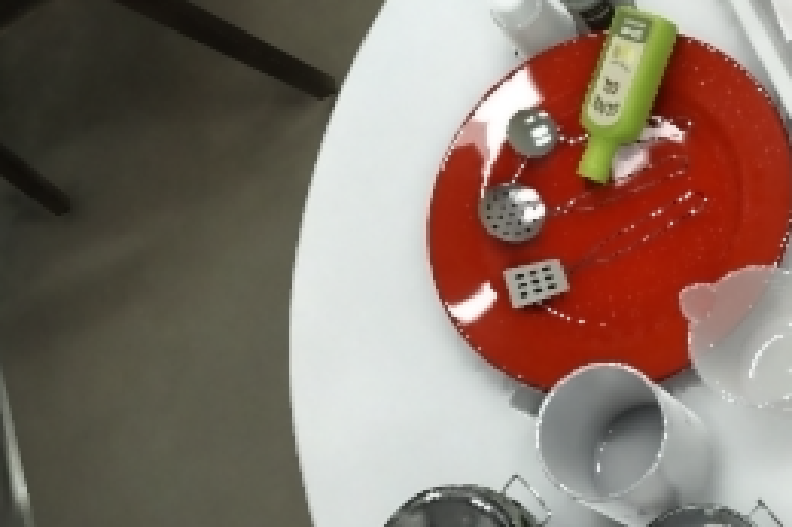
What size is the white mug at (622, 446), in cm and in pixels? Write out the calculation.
Real span ≈ 9.7 cm
Opposite edges: (581, 369), (658, 514)
Span in the image = √((658 − 581)² + (514 − 369)²) = 164 px
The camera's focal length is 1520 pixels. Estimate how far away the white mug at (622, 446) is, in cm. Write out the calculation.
Distance from the camera = focal length × real span / span in the image = 1520 × 9.7 / 164 = 89.9 cm
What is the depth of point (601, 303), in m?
1.002
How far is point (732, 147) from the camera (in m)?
0.999
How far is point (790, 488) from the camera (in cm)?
91.5
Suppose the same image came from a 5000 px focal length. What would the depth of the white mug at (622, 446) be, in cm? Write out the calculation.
Distance from the camera = focal length × real span / span in the image = 5000 × 9.7 / 164 = 295.7 cm
